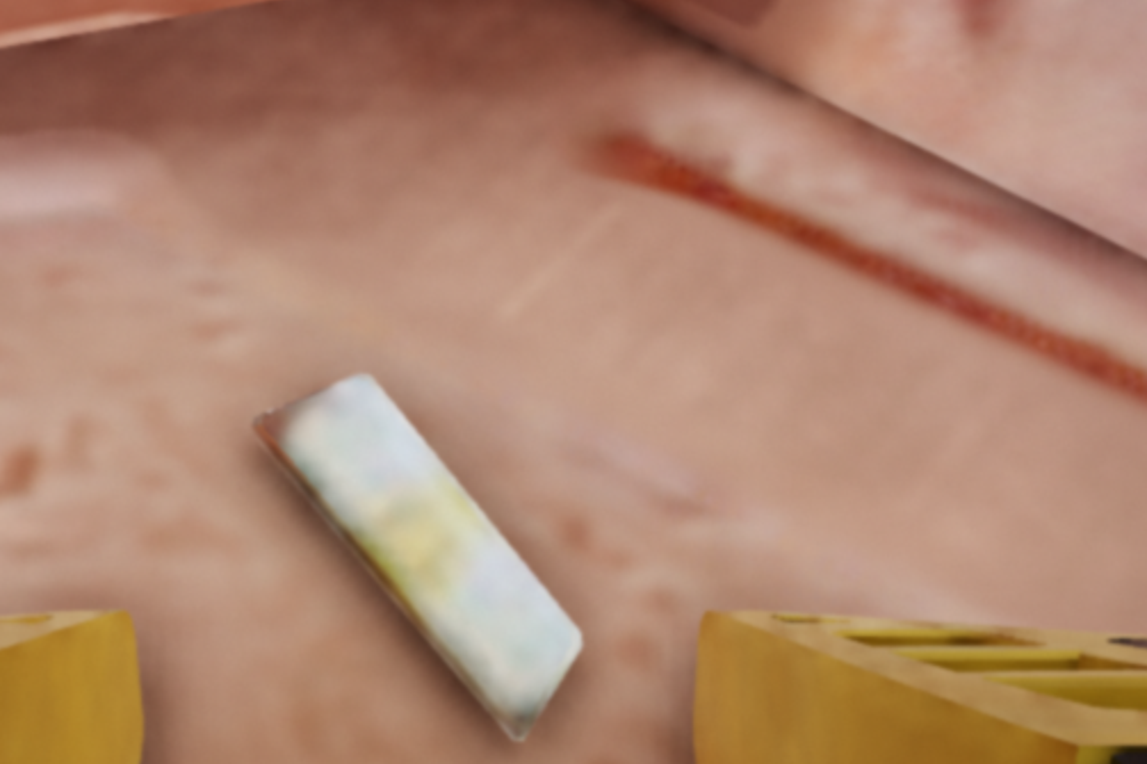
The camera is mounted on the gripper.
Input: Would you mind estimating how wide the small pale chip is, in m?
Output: 0.013 m
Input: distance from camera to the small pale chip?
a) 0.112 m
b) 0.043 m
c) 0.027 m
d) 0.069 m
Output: a)
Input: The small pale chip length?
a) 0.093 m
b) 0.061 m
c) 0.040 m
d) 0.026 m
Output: c)
